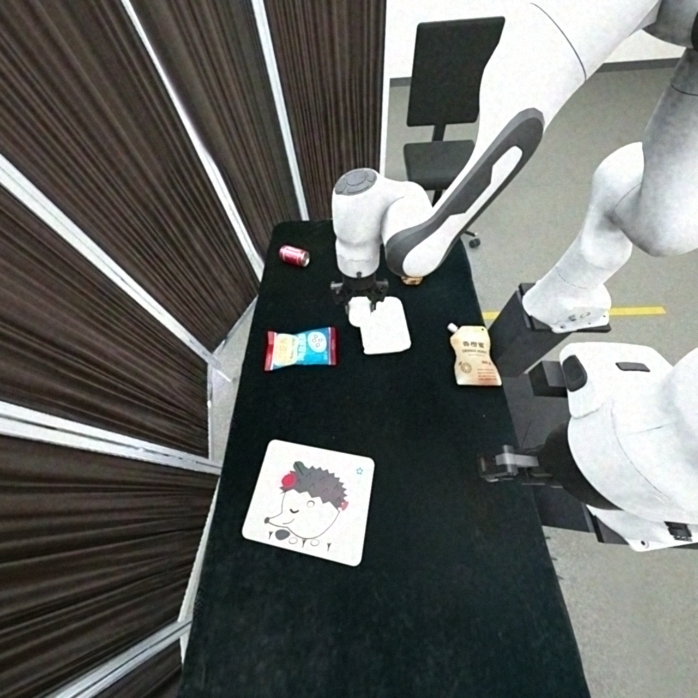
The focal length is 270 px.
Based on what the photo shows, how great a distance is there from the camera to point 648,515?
0.178 metres

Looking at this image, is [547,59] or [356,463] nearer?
[547,59]

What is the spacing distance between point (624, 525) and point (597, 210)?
24.87 inches

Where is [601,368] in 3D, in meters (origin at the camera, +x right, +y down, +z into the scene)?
(0.195, 0.015, 0.211)

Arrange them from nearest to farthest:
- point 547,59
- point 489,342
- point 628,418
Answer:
point 628,418
point 547,59
point 489,342

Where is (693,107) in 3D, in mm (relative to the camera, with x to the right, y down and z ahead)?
(471, -330, 375)

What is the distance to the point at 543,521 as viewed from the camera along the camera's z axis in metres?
0.708

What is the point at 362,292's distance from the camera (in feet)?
2.119

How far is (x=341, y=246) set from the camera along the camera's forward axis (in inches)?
20.58

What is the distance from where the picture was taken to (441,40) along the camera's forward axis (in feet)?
4.446

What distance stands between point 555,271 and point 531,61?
53.0 centimetres

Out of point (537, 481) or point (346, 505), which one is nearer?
point (537, 481)

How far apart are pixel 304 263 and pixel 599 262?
0.797 meters

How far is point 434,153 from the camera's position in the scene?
1.653m

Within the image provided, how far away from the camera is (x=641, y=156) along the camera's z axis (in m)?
0.512

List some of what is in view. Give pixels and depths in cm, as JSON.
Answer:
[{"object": "spouted pouch", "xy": [470, 362], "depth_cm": 72.7}, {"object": "cartoon mousepad", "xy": [331, 517], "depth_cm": 59.5}]

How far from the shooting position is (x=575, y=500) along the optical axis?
60.4cm

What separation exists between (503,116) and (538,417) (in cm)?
125.0
